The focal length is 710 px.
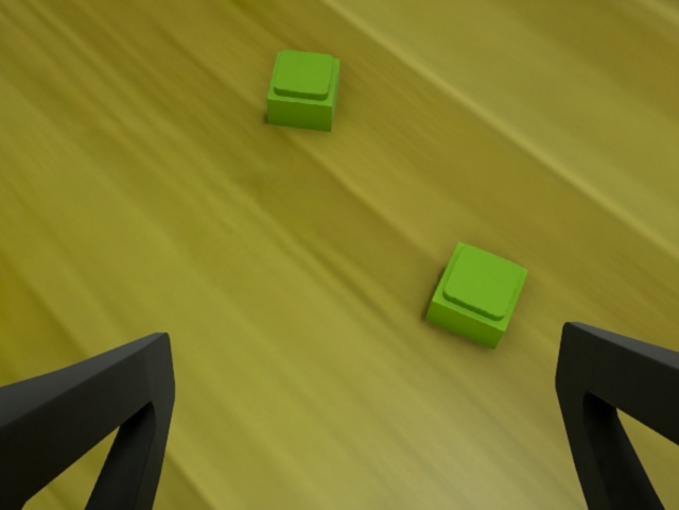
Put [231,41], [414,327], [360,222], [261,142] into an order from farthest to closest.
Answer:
[231,41]
[261,142]
[360,222]
[414,327]

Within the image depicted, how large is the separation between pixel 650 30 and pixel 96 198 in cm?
31.3

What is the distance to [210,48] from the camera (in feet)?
1.25

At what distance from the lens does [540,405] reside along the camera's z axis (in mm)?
288

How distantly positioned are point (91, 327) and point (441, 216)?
0.537ft

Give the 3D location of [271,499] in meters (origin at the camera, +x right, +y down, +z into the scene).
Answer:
(-0.026, 0.092, 0.267)

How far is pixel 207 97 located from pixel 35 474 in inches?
12.02

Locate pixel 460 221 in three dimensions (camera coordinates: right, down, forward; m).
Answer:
(0.057, -0.016, 0.331)

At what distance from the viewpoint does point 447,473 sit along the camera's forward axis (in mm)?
274

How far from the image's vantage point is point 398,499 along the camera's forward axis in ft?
0.88

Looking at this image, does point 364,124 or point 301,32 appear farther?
point 301,32

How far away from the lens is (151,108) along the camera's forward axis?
1.178 ft

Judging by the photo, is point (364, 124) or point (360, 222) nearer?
point (360, 222)

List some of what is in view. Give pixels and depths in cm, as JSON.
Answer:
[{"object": "light green square brick", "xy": [487, 301], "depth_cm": 28.4}]

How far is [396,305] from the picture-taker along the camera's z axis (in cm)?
30.9

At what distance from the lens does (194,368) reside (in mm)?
291

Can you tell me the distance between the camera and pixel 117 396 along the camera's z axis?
10.4 cm

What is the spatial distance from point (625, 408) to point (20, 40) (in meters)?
0.37
